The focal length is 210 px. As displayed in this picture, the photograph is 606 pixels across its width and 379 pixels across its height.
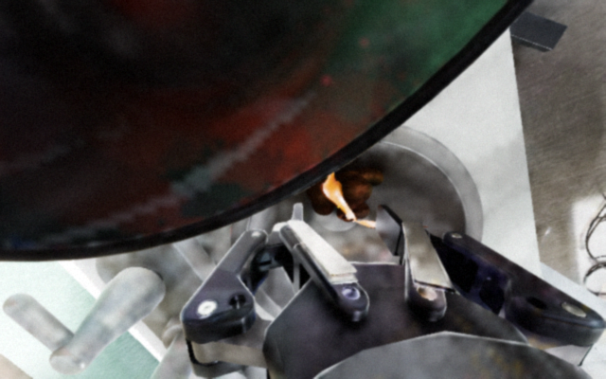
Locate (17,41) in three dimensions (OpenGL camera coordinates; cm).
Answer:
(-9.2, 4.8, -6.7)

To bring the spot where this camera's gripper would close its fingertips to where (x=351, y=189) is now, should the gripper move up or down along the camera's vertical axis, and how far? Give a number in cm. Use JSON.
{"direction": "up", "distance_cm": 1.9}

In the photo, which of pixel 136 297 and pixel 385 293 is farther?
pixel 136 297

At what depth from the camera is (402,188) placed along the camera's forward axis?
0.17 metres

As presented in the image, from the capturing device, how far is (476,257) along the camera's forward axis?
100 millimetres

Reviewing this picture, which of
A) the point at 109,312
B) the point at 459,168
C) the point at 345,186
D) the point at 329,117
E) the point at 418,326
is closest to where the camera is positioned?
the point at 329,117

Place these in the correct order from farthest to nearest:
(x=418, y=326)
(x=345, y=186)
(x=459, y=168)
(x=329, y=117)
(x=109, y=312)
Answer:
(x=345, y=186)
(x=459, y=168)
(x=109, y=312)
(x=418, y=326)
(x=329, y=117)

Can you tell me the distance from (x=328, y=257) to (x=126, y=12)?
0.11 meters

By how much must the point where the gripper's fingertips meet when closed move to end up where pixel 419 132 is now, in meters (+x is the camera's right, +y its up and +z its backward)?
(0.034, 0.050, 0.058)

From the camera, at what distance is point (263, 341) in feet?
0.22

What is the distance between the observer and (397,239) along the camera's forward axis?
13.1 centimetres

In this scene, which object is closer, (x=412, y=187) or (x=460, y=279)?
(x=460, y=279)

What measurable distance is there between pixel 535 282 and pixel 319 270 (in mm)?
85

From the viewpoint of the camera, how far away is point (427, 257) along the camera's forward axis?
82mm

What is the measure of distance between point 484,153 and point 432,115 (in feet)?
0.13

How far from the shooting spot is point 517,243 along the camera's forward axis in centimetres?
13.7

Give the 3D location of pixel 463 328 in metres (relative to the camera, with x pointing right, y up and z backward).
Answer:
(0.051, -0.044, -0.066)

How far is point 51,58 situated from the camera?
7.0 cm

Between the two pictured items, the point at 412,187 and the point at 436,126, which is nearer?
the point at 436,126

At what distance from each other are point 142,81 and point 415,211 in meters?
0.19

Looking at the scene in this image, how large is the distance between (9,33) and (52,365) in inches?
4.76

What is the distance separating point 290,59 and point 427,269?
0.288 feet

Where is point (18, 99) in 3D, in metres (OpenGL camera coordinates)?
(-0.084, 0.027, -0.062)

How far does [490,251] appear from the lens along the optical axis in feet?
0.33

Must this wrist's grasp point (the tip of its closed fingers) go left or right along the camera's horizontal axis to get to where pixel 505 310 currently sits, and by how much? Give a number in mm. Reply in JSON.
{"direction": "right", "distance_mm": 48}

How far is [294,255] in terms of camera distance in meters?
0.10

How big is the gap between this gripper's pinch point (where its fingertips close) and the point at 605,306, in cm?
54.6
